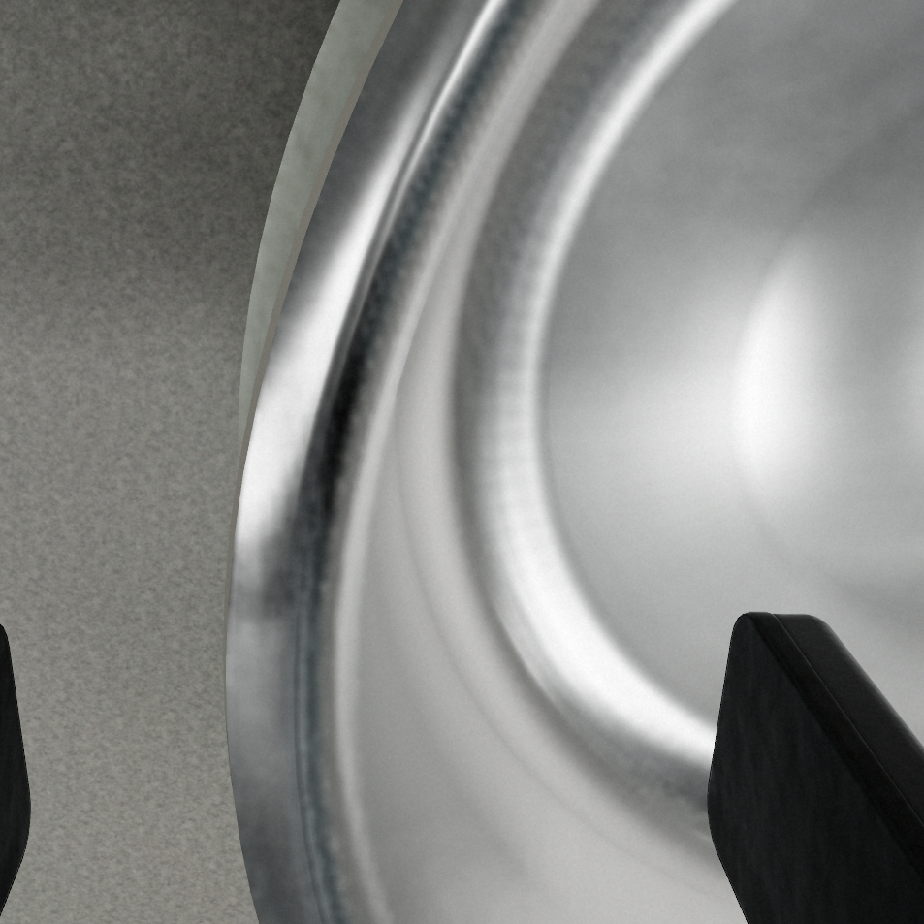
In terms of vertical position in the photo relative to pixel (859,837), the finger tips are further up.
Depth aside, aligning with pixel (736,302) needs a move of 0.061 metres to the right and 0.010 metres up.
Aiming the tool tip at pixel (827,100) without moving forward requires 0.070 metres to the right and 0.041 metres up.
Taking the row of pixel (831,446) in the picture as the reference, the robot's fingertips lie below it.
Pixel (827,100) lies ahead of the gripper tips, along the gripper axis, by 0.096 metres.
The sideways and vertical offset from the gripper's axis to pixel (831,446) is 0.080 metres to the right and 0.014 metres down.
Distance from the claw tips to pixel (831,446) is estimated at 0.125 metres.
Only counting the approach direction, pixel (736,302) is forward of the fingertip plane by 0.096 metres.
